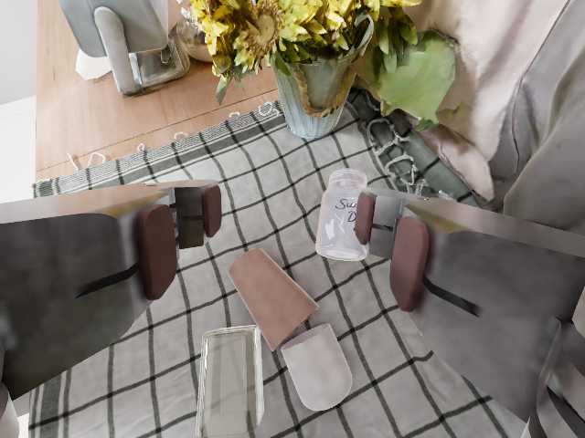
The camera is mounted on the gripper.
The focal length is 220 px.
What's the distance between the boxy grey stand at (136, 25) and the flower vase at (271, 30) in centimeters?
~36.5 centimeters

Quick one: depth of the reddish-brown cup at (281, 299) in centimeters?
I'd estimate 25.1 centimeters.

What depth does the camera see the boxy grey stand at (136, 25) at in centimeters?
Estimated at 39.2 centimeters.

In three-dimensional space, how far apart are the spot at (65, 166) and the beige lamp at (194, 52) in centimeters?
It comes to 36.1 centimeters.

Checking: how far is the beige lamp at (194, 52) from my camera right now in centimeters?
Around 50.5 centimeters.

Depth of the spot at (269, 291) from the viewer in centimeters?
About 25.7 centimeters.

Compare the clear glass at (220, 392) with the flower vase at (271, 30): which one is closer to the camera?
Should be the flower vase.

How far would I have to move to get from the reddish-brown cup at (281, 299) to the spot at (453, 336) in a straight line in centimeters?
Around 21.3 centimeters.

